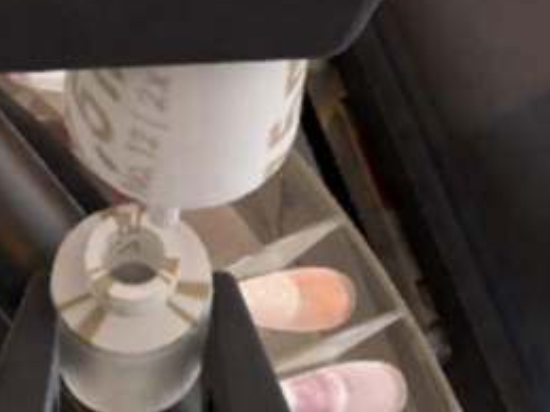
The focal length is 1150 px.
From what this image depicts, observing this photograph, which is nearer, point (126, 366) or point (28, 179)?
point (126, 366)

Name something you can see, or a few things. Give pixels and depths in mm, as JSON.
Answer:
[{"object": "polish bottle", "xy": [317, 294], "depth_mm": 400}, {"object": "white bottle", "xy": [136, 353], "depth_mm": 146}]

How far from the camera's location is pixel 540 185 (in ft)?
2.577

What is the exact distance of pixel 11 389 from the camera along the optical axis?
0.136 m

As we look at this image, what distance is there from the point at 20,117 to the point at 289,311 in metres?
0.111

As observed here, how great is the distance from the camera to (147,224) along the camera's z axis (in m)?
0.142

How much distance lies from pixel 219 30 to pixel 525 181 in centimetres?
74.4

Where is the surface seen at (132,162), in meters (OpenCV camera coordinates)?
(-0.011, -0.003, 0.088)

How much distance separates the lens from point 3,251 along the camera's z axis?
7.47 inches

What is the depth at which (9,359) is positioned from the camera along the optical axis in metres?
0.140

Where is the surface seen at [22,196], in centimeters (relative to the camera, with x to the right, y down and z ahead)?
(-4.0, -0.2, 19.2)

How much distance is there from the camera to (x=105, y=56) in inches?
2.59

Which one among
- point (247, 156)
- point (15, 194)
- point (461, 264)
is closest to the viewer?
point (247, 156)

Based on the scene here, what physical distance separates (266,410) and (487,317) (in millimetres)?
657

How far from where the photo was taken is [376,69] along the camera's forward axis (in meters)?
0.842

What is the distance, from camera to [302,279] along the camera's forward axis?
1.303 feet

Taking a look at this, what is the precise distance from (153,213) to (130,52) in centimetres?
5.6

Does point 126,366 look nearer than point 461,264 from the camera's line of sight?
Yes
